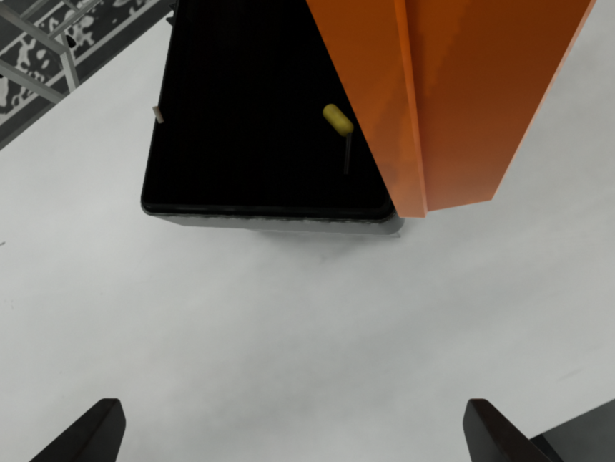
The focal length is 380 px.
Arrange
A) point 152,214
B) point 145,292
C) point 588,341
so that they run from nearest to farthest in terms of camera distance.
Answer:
point 152,214
point 588,341
point 145,292

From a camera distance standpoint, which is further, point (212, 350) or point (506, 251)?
point (212, 350)

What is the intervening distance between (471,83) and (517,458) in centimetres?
7.6

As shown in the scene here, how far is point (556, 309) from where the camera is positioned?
0.993 feet

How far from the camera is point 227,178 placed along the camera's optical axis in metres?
0.348

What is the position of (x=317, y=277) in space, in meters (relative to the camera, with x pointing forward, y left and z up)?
(0.370, -0.010, -0.045)

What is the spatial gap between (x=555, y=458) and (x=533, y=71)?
81.4cm

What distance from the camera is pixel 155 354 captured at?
413 mm

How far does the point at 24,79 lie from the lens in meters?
1.297

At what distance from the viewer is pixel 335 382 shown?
13.67 inches

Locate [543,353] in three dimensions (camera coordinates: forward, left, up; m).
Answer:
(0.300, -0.183, -0.095)

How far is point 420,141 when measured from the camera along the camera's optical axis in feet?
0.341

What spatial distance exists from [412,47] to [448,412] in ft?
1.049

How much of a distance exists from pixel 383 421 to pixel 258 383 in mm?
120

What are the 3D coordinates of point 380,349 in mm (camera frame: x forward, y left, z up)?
(340, -64, -104)

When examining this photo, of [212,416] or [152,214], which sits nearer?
[152,214]

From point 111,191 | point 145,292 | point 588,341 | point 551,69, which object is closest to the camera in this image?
point 551,69

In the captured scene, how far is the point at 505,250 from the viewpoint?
1.056 ft

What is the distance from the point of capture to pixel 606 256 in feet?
0.979

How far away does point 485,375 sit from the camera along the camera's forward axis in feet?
1.018

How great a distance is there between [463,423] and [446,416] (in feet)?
0.816

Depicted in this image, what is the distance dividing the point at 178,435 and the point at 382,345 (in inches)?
8.85
